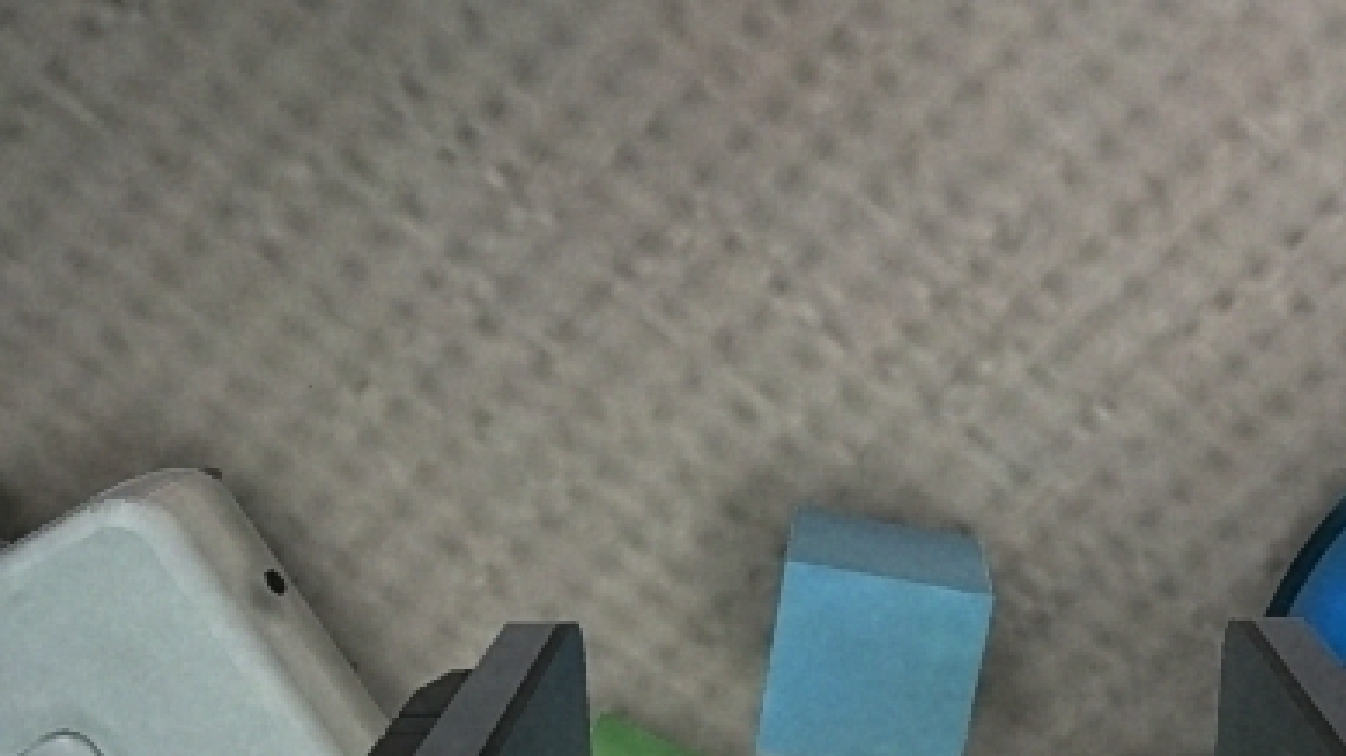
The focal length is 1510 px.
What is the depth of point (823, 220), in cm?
26.6
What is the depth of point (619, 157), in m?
0.263
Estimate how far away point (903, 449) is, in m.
0.278
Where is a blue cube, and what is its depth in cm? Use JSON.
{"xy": [893, 709], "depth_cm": 25.6}
